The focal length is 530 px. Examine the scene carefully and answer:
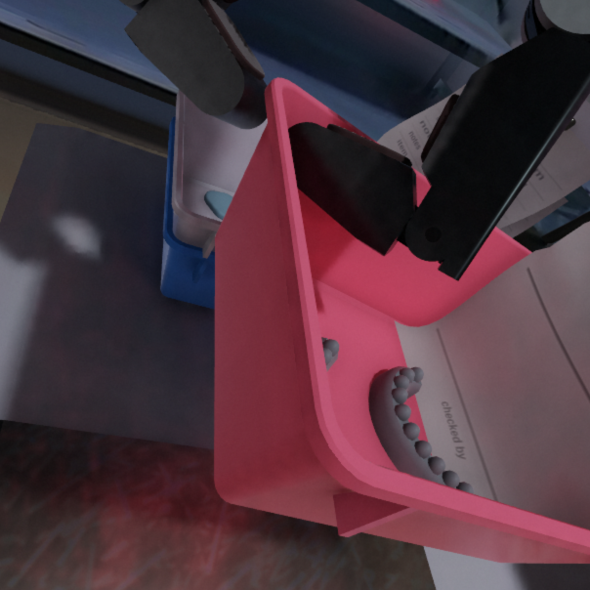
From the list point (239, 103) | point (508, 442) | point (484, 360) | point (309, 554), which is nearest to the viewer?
point (239, 103)

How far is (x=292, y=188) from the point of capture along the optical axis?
15.1 centimetres

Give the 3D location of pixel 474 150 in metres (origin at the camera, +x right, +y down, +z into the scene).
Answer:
(0.054, -0.044, 0.168)

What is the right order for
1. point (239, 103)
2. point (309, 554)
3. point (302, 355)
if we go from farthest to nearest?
point (309, 554), point (239, 103), point (302, 355)

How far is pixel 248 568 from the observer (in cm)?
28.1

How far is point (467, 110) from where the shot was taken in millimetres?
167

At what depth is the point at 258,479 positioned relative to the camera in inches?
5.35

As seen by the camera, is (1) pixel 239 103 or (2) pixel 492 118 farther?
(1) pixel 239 103

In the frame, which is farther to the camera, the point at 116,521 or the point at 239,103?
the point at 116,521

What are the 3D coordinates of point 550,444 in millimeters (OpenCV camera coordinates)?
(108, 64, 238)

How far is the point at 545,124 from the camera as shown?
0.533 ft

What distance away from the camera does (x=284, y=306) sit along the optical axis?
0.14 metres

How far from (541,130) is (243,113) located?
9.9 cm

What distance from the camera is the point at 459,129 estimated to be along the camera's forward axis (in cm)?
16.8

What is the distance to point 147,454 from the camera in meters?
0.29

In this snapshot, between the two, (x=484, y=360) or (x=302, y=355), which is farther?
(x=484, y=360)

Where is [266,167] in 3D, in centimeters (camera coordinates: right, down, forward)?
(-1.1, -4.5, 18.6)

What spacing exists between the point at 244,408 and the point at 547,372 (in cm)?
16.7

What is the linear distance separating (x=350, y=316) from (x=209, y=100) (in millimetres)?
127

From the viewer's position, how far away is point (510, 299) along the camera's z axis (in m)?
0.28

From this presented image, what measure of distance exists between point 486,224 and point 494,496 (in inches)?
5.11

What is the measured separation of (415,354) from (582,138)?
6.74 inches

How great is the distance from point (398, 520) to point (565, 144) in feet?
0.89
